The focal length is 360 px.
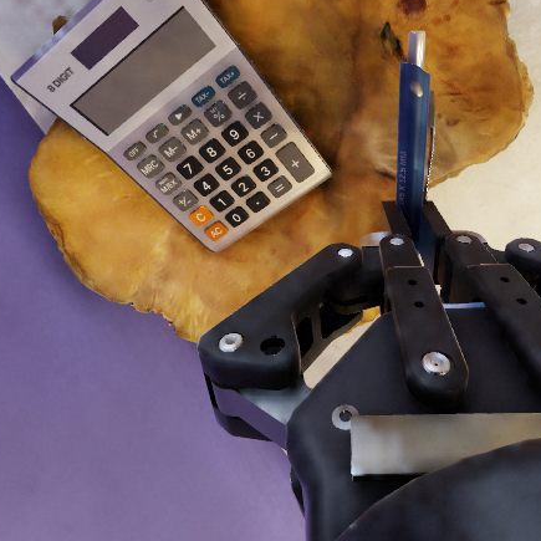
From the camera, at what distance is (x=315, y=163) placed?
0.216m

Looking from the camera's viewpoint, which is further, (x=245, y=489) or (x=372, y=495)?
(x=245, y=489)

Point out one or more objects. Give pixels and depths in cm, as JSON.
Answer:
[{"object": "blue pen", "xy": [414, 107], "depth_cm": 12.0}, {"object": "silver calculator", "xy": [120, 69], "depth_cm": 19.2}]

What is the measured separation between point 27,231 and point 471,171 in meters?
0.307

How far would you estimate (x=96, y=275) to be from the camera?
278 mm

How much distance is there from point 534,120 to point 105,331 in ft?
1.110

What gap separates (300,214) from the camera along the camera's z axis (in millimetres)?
250

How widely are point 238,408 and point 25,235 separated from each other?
24.9 cm

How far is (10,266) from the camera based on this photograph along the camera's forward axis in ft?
0.877

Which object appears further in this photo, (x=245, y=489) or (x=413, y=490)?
(x=245, y=489)

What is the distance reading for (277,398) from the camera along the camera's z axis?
85 mm

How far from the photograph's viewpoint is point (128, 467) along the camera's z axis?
296 mm

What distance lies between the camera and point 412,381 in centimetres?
6.8

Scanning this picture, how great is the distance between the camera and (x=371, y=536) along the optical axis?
1.69 inches

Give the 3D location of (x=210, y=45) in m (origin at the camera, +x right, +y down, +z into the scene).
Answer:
(-0.028, -0.120, 0.183)

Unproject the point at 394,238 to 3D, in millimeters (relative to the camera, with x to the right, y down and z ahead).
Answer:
(45, -13, 119)

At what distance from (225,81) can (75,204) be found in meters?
0.131
